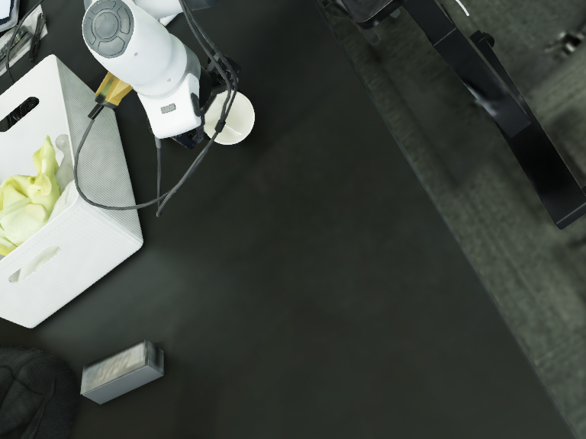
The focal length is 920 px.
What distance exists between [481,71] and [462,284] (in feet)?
2.826

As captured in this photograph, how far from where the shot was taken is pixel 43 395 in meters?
1.415

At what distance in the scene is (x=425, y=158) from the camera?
2196 mm

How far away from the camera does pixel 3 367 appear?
1.494 metres

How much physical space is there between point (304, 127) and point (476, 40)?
0.964 metres

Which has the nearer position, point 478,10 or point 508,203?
point 508,203

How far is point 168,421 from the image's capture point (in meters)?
1.282

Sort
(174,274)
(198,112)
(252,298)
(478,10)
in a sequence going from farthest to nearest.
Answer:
(478,10) > (174,274) > (252,298) > (198,112)

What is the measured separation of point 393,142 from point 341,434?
0.409 m

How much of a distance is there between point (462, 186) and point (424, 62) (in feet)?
1.351

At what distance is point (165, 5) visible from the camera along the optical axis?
114.8 cm

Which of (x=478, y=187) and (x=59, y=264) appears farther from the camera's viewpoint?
(x=478, y=187)

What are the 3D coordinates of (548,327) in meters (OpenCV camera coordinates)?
(0.505, 0.214, 1.817)

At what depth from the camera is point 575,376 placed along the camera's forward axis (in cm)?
173.9

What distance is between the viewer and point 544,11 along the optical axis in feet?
7.190

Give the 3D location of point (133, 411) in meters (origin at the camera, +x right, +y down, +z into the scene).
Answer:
(-0.230, 0.278, 1.330)

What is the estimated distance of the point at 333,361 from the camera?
1.165 m
